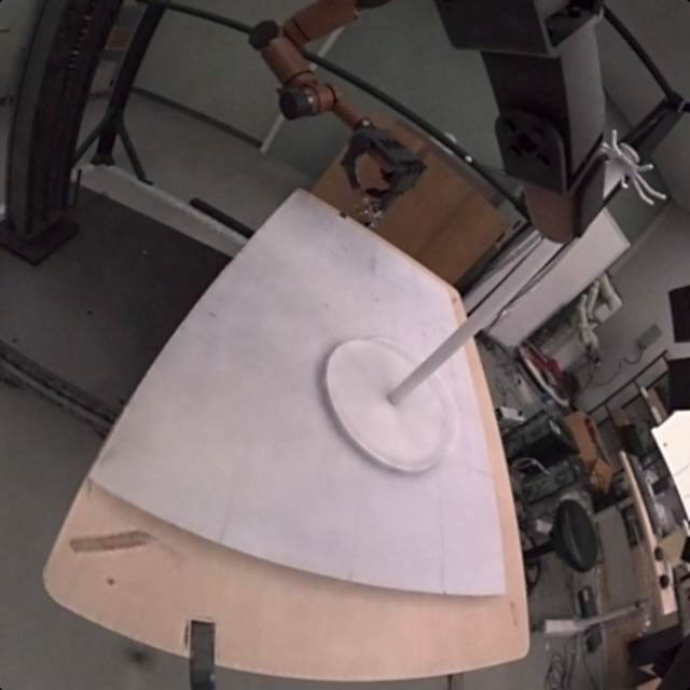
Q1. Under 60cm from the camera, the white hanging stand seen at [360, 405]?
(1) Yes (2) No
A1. (1)

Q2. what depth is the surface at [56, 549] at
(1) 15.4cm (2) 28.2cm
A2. (1)

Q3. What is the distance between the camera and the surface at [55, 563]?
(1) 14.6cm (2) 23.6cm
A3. (1)

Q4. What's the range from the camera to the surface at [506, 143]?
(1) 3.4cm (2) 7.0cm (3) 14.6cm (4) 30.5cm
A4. (2)

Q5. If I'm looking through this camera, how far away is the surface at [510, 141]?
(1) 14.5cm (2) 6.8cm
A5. (2)

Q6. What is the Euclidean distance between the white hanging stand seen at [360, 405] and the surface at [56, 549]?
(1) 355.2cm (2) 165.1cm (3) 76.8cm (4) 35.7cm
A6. (4)

